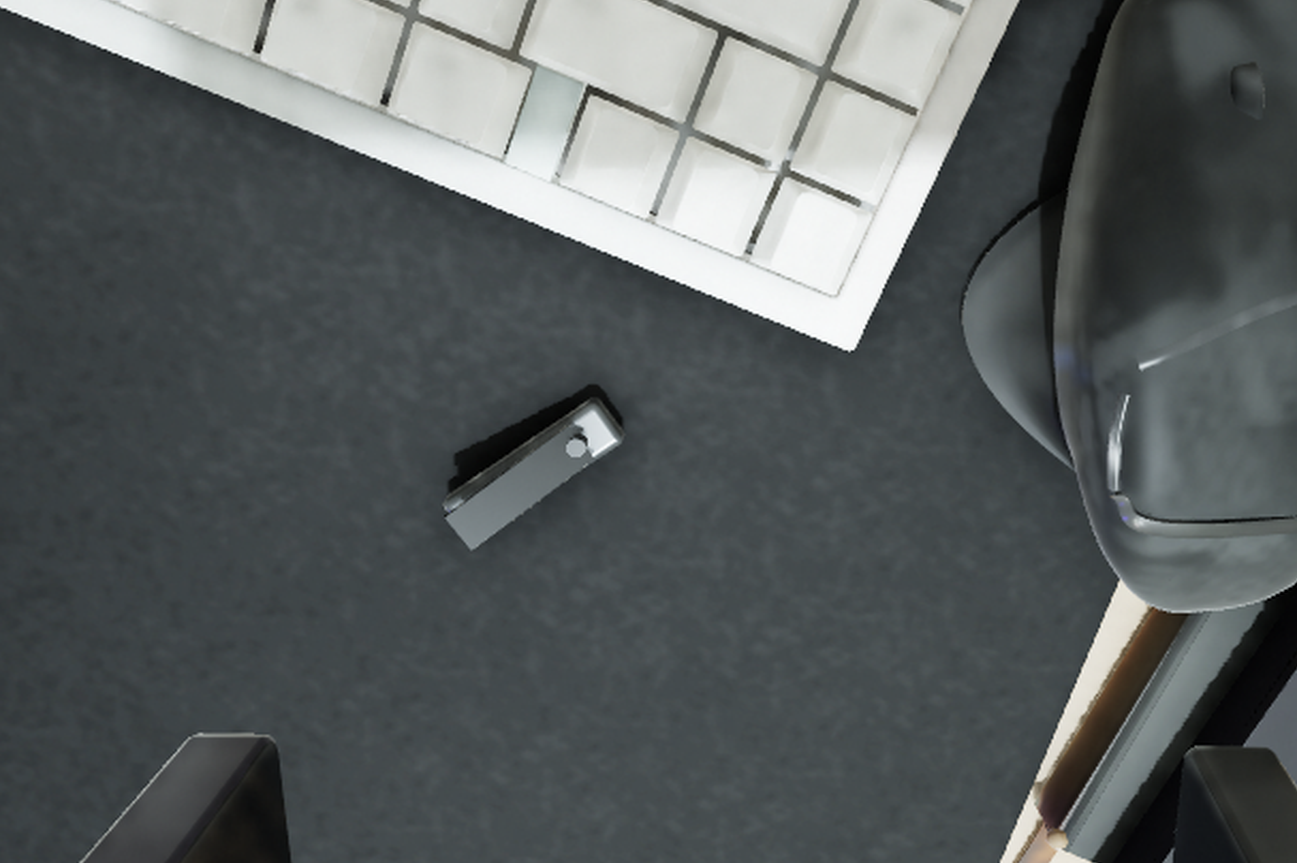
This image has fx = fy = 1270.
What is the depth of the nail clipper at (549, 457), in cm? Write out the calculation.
Actual size ~ 3.9 cm
Edge pixels: (453, 527), (610, 414)
Apparent size = sqrt((610 - 453)**2 + (527 - 414)**2) = 193 px
Distance = focal length * actual size / apparent size = 1270 * 3.9 / 193 = 25.7 cm
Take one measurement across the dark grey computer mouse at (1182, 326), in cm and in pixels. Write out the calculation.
Actual size ~ 11.9 cm
Edge pixels: (1122, 2), (1235, 606)
Apparent size = sqrt((1235 - 1122)**2 + (606 - 2)**2) = 614 px
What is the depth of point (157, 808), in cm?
10.0
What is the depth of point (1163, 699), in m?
0.277
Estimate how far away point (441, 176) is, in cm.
23.7
